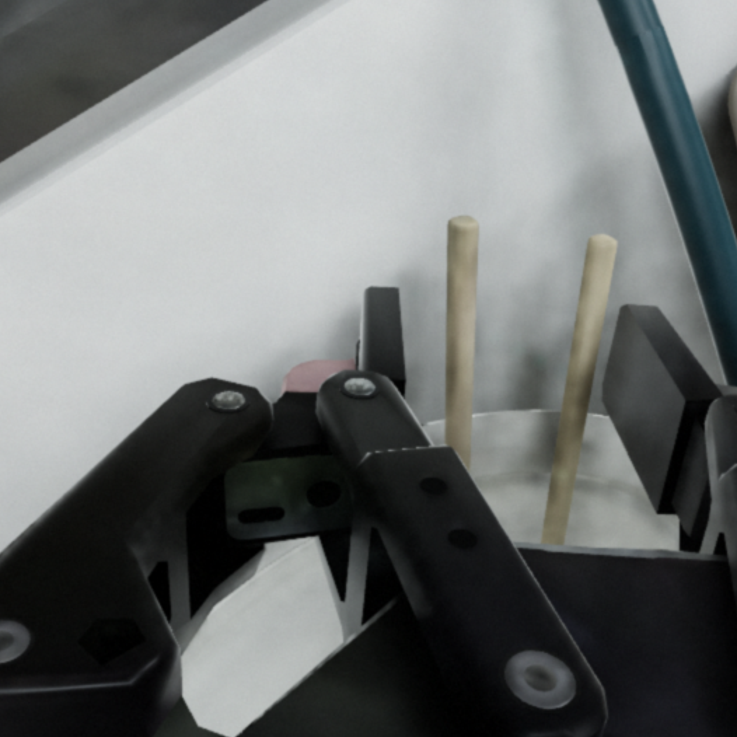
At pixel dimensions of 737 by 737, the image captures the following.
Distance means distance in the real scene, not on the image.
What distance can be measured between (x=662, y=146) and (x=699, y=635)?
0.312 feet

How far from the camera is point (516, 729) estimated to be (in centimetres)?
7.3

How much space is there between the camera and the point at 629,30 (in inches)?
6.09

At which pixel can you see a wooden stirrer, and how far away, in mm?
(460,292), 153 mm

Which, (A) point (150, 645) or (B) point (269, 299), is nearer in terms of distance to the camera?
(A) point (150, 645)

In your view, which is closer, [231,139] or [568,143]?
[231,139]

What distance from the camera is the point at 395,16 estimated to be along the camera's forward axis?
0.164 metres

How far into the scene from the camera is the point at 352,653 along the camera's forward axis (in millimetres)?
89

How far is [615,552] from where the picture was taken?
0.343 feet

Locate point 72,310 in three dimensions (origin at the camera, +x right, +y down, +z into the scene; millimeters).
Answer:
(-53, -10, 157)

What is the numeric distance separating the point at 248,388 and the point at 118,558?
3.8 centimetres

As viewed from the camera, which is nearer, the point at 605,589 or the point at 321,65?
the point at 605,589

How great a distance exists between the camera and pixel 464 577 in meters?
0.087

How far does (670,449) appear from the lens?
0.467 ft

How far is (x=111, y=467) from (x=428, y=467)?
3.8 centimetres

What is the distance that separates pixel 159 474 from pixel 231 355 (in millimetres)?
71

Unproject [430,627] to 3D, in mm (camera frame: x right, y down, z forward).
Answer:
(6, 24, 86)

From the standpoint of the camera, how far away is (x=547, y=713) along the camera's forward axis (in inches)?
2.92
